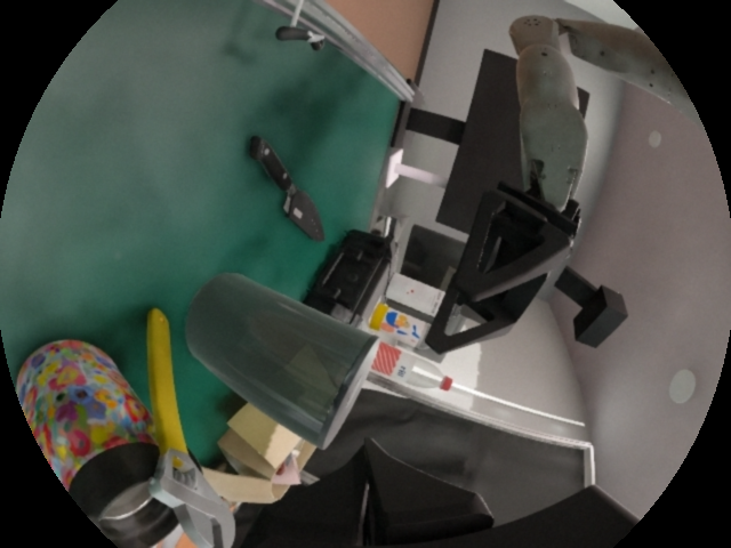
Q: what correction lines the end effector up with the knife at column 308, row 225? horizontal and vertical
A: Aiming the tool tip at the knife at column 308, row 225 without moving forward requires 9.0 cm left and 17.7 cm up.
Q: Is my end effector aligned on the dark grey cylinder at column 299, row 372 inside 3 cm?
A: No.
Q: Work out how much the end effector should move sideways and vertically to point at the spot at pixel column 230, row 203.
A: Lining up the fingers on the spot at pixel column 230, row 203 means moving them 14.1 cm left and 16.2 cm up.
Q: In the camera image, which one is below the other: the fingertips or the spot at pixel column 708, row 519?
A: In the camera image, the spot at pixel column 708, row 519 is below the fingertips.
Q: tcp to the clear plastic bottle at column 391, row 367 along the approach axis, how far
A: In the gripper's forward direction, the gap from the tips to the clear plastic bottle at column 391, row 367 measures 40.3 cm.
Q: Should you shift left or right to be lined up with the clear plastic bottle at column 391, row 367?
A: Relative to my fingers, the clear plastic bottle at column 391, row 367 is on my right.
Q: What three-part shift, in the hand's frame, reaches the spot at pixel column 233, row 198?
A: The TCP reaches the spot at pixel column 233, row 198 after a tool-frame translation of 13.8 cm left, 16.9 cm up and 12.5 cm forward.
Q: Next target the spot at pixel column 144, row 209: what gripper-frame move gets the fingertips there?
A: From the current fingertip position, the spot at pixel column 144, row 209 is reached by moving 17.3 cm left, 13.4 cm up and 3.6 cm forward.
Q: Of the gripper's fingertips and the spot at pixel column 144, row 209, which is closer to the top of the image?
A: The spot at pixel column 144, row 209 is closer to the top edge than the gripper's fingertips.
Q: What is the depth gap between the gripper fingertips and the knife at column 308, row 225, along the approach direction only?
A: Measured along the approach axis, the fingertips are short of the knife at column 308, row 225 by 28.2 cm.
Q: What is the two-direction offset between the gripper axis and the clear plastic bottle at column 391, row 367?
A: The alignment correction needed for the clear plastic bottle at column 391, row 367 in the gripper's own frame is 5.1 cm right and 8.0 cm down.
